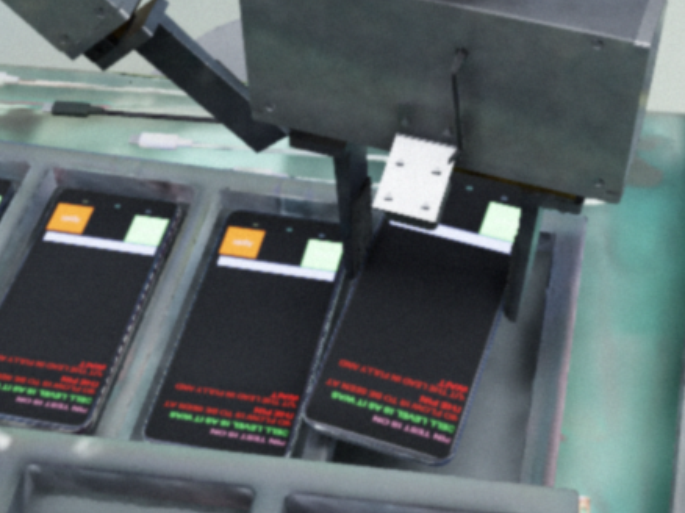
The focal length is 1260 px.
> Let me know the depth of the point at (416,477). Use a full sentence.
The picture puts the point at (416,477) at a depth of 0.465 m.
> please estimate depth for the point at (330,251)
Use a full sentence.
The depth of the point at (330,251) is 0.683 m.
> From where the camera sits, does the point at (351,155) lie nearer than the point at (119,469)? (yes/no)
no
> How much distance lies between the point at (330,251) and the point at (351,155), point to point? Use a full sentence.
The point at (330,251) and the point at (351,155) are 0.122 m apart.
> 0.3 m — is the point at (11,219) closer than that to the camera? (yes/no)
no
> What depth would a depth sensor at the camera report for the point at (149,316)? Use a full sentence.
Measured from the camera, the point at (149,316) is 0.647 m away.
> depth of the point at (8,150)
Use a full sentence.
The camera sees the point at (8,150) at a depth of 0.735 m.
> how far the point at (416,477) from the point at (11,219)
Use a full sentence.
The direct distance between the point at (416,477) and the point at (11,219) works out to 0.329 m.
